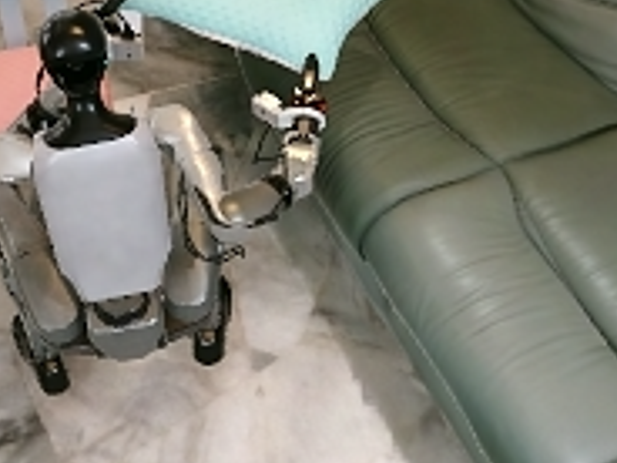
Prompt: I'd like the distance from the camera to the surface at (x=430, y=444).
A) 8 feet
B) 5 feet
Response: A

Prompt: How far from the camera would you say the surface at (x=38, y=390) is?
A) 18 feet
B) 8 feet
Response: B

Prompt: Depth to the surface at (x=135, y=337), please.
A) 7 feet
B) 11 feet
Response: A

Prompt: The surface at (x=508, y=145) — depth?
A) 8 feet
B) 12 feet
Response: A

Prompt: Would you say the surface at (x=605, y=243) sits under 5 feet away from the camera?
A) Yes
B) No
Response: B

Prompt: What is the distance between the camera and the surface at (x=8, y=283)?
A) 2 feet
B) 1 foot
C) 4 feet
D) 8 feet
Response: D

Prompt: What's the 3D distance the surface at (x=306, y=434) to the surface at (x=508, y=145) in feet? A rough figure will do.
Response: 2 feet.

